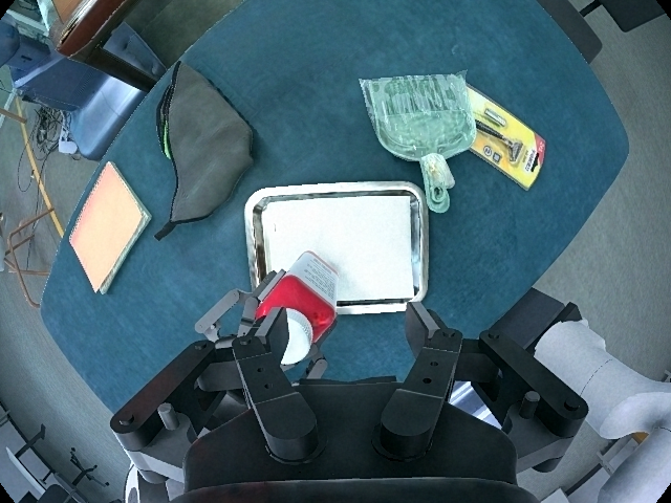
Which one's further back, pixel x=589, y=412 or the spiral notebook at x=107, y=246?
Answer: the spiral notebook at x=107, y=246
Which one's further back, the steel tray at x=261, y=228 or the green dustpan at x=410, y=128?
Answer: the steel tray
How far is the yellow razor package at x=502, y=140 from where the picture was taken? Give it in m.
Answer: 0.363 m
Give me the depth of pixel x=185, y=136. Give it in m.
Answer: 0.350 m
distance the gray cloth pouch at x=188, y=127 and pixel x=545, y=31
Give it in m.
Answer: 0.680 m
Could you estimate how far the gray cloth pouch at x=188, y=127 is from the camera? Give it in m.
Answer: 0.349 m
